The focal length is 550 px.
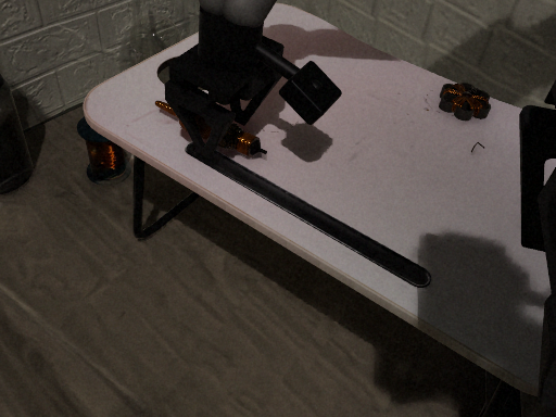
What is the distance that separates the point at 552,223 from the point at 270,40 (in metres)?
0.387

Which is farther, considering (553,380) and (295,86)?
(295,86)

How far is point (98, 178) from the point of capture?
91.0 centimetres

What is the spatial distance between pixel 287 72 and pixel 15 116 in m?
0.534

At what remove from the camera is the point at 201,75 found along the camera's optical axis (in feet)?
1.571

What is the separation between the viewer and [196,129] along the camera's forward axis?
0.537 m

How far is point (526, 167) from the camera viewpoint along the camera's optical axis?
265mm

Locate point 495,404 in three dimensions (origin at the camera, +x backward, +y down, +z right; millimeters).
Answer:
(-542, 194, 216)

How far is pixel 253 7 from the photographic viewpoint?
17.59 inches

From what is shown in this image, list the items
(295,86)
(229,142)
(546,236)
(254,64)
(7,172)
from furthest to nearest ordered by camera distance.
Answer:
(7,172) > (229,142) > (254,64) > (295,86) > (546,236)

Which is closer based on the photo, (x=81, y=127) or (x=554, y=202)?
(x=554, y=202)

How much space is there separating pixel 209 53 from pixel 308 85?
0.093 meters

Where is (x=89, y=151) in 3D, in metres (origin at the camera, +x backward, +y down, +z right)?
(-0.873, -0.091, -0.301)

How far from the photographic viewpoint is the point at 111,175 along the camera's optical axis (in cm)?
90.4

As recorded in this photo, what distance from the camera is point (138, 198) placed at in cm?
74.3

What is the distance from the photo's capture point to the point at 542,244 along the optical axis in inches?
11.60

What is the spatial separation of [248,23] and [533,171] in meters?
0.277

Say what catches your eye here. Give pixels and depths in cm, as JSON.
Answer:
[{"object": "copper-wound grey flower ring", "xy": [468, 99], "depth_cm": 66.1}]
